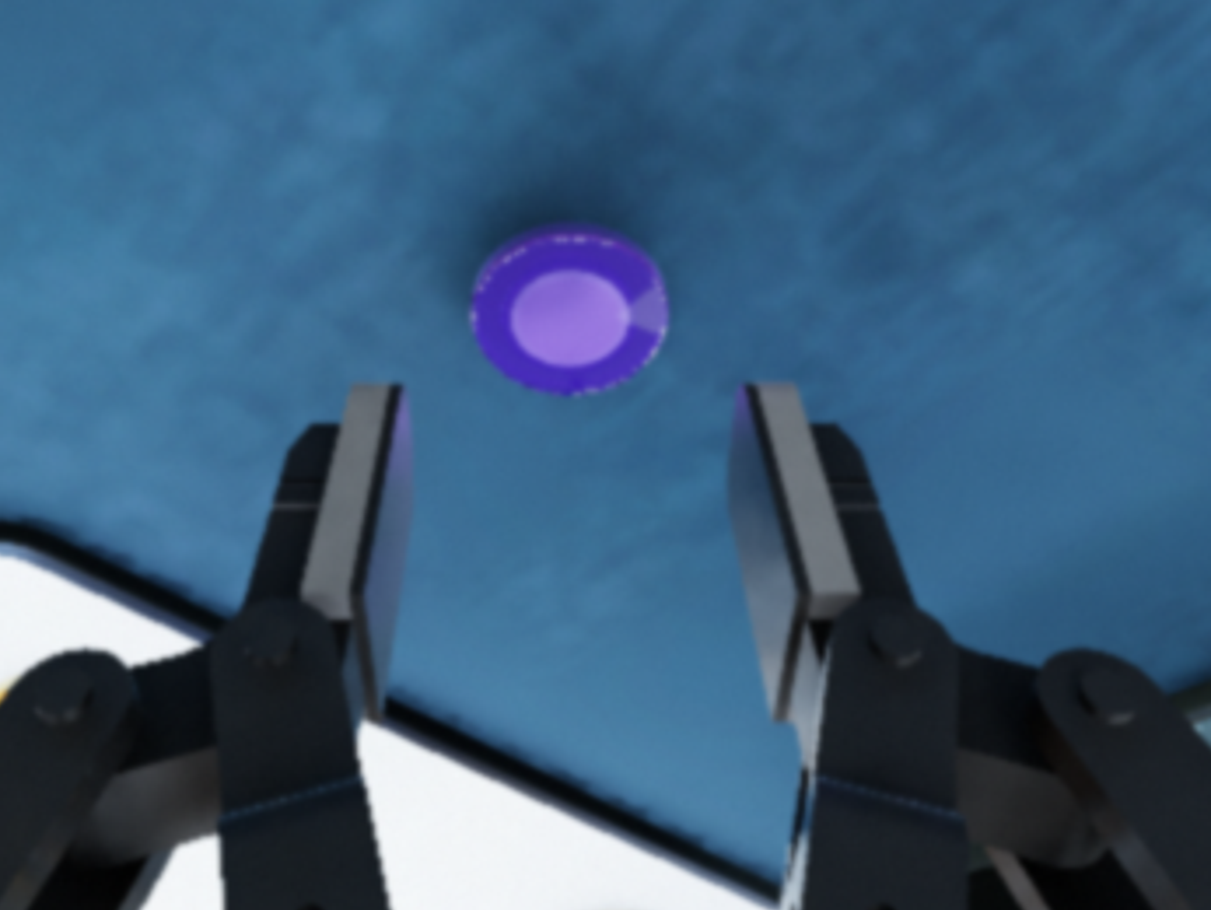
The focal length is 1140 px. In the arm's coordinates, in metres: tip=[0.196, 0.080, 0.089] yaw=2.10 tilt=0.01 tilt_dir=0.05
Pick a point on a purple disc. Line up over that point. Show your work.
Purple disc: pixel (558, 306)
Where the gripper would land: (569, 330)
Error right in the picture ≈ -0.002 m
Error up in the picture ≈ 0.005 m
Picture right, in the arm's axes = (cos(yaw), sin(yaw)) = (cos(2.10), sin(2.10)) = (-0.505, 0.863)
Picture up, in the arm's axes = (-sin(yaw), cos(yaw)) = (-0.863, -0.505)
Move = error right · picture right + error up · picture up = -0.002 · (-0.505, 0.863) + 0.005 · (-0.863, -0.505) = (-0.003, -0.004) m
Target = tip + move = (0.196, 0.080) + (-0.003, -0.004) = (0.193, 0.076) m
Length of the move = √((-0.003)² + (-0.004)²) = 0.005 m
Lined up before moving (within 0.02 m)? 0.005 < 0.02, so yes
